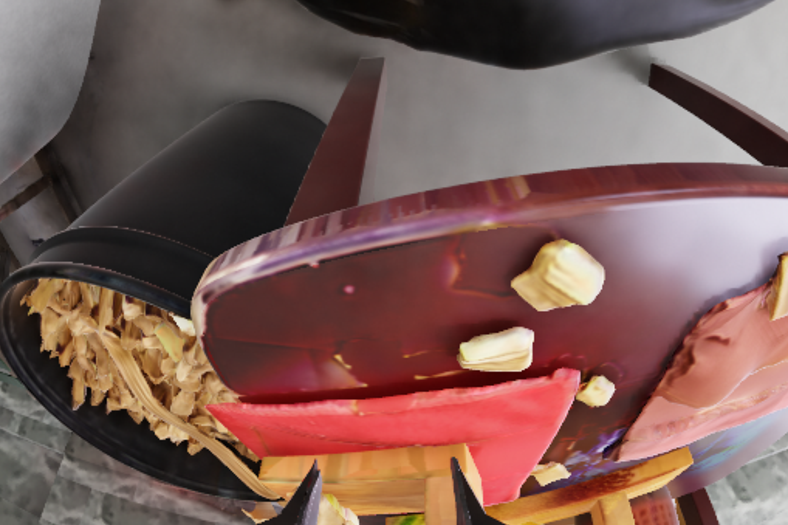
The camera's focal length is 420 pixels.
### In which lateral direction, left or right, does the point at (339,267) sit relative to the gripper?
left

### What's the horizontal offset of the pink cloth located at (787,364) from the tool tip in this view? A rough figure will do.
0.23 meters to the right

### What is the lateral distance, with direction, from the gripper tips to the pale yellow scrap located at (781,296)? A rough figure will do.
0.16 meters to the right

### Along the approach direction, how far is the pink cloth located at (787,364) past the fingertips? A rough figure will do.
0.05 meters

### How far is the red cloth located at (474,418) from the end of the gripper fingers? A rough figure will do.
0.05 meters

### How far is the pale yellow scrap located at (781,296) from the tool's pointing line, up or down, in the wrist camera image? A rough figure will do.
0.05 meters up

